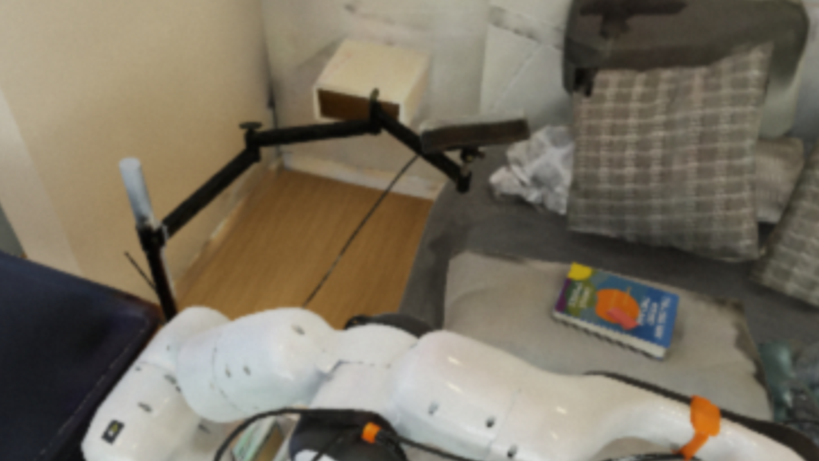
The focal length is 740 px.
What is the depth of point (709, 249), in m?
1.89
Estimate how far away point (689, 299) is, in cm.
166.5
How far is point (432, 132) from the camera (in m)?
1.12
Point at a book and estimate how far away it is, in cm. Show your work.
Pixel: (659, 312)
Opposite edges: (564, 285), (672, 328)
Span in pixels = √((672 − 564)² + (328 − 285)²) = 116 px
Real span ≈ 23.6 cm
Distance = focal length × real span / span in pixels = 740 × 23.6 / 116 = 150.6 cm
